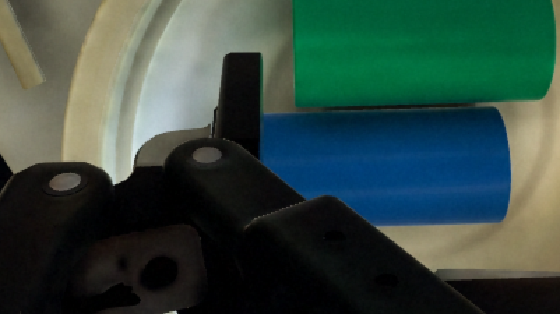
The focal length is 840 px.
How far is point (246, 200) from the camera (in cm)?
10.4
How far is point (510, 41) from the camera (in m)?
0.188
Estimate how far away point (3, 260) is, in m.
0.095
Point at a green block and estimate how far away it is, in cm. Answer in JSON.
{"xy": [366, 28], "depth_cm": 18.8}
